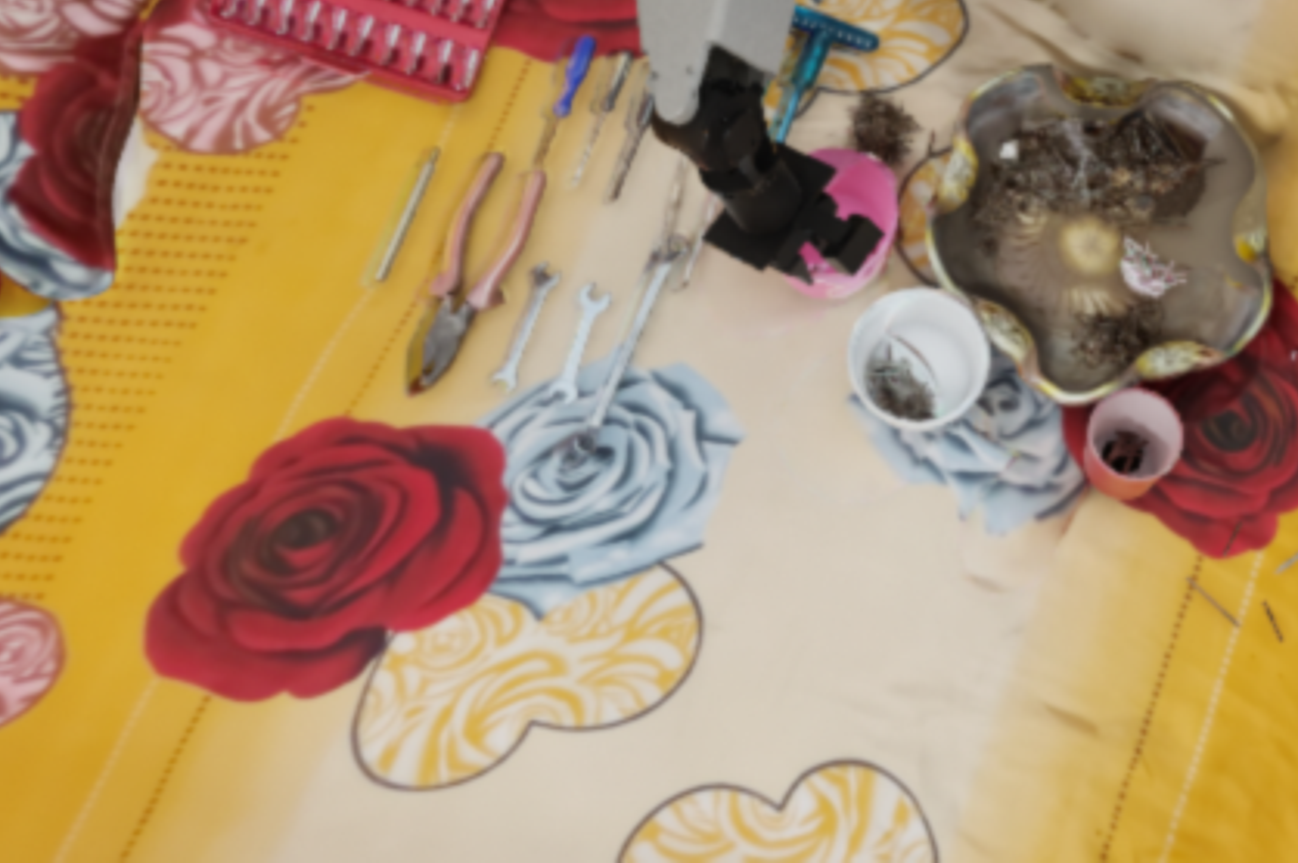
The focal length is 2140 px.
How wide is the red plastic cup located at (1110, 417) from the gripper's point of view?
0.09 metres
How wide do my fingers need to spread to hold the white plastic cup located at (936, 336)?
0.12 metres
